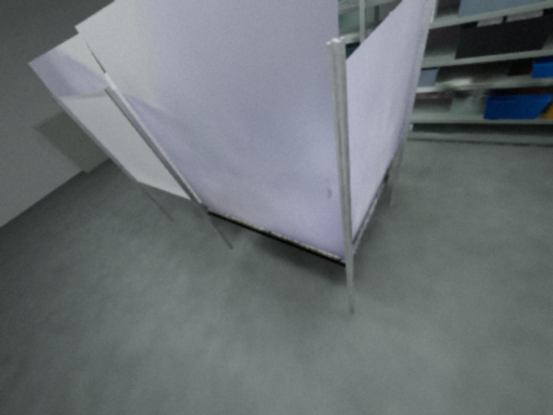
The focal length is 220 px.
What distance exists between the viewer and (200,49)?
73.1cm

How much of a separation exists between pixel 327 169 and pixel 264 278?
5.201 ft

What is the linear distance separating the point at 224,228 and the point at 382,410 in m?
2.121

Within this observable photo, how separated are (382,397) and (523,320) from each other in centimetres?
101.6

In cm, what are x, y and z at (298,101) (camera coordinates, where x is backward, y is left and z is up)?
(-67.2, -6.6, 31.8)

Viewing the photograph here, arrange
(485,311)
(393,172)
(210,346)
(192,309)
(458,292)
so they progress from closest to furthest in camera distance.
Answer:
(485,311) → (458,292) → (210,346) → (192,309) → (393,172)

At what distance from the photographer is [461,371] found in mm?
1348

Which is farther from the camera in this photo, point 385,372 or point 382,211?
point 382,211

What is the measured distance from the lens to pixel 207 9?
0.623m

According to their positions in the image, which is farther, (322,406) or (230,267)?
(230,267)

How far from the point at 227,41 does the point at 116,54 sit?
2.278 feet

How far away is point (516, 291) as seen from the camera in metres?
1.530

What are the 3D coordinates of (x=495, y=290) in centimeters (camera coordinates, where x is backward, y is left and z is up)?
(-156.8, -152.6, -57.6)

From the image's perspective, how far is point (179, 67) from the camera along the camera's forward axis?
84.1cm

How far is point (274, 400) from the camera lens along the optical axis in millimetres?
1506

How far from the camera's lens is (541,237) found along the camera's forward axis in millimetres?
1706

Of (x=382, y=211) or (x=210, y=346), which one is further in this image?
(x=382, y=211)

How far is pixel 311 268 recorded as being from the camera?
6.781 feet

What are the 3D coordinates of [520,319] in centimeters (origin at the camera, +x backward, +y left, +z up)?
(-143.0, -155.0, -71.1)

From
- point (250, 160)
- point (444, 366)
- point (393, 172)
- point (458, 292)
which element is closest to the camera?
point (250, 160)

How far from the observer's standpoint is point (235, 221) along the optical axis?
1691 millimetres

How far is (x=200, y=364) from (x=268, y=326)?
0.608 meters

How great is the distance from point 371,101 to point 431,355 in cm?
159.9
